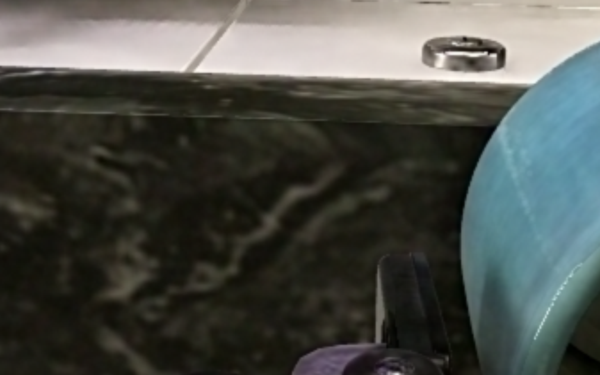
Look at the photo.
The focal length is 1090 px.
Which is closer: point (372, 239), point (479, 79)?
point (372, 239)
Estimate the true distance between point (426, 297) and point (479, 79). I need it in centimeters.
15.3
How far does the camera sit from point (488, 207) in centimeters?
18.3
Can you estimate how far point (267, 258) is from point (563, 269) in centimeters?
10.1
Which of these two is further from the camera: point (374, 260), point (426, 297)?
point (374, 260)
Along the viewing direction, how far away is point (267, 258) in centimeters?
23.0
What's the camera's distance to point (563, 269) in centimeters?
13.8
